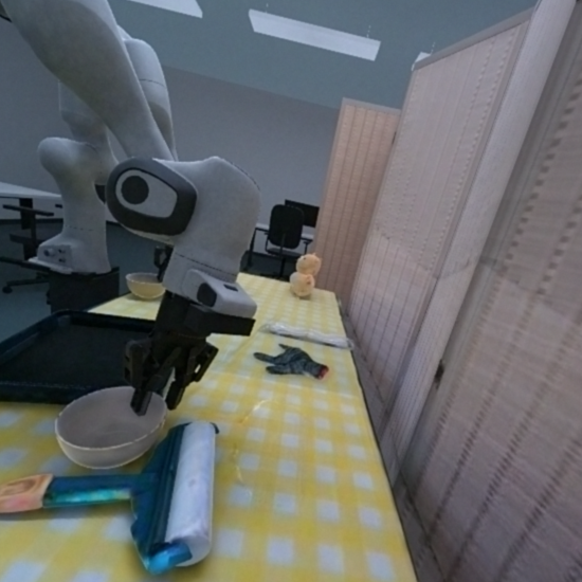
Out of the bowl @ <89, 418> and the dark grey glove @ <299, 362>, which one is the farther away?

The dark grey glove

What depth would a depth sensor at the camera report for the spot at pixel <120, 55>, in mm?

Approx. 415 mm

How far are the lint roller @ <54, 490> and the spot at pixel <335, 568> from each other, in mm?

Approx. 302 mm

